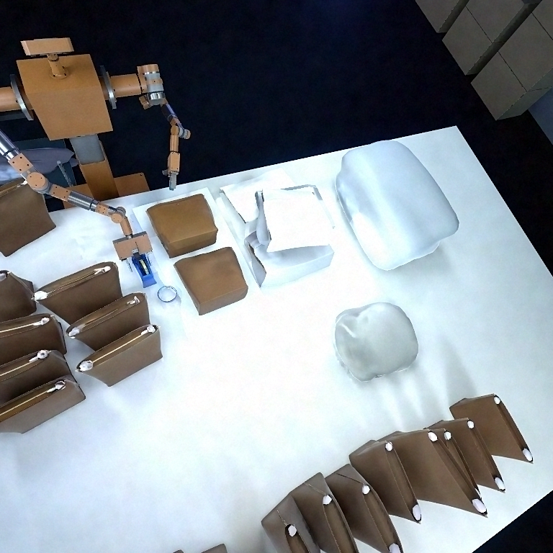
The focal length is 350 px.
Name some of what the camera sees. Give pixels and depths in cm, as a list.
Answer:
- white package (286, 225): 174.2 cm

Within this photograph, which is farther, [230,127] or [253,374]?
[230,127]

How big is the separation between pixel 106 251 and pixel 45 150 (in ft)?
4.344

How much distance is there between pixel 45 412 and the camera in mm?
1413

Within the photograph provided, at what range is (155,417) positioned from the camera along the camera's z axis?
1.621 meters

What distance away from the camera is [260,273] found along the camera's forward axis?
6.490 feet

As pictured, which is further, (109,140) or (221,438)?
(109,140)

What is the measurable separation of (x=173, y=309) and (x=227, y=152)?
185.1 centimetres

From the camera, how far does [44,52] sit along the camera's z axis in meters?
1.249

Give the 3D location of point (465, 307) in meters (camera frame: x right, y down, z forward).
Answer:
(1.180, 0.195, 2.215)

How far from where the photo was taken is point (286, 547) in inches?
53.13

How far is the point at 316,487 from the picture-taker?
1534 millimetres

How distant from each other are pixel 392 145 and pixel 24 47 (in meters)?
1.788

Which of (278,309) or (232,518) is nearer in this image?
(232,518)

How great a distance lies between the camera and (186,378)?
170.7 centimetres

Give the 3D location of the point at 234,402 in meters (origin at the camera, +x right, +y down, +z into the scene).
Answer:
(-0.204, 0.612, 1.718)

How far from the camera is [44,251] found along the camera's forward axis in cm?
175.5

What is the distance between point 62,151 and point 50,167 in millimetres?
145
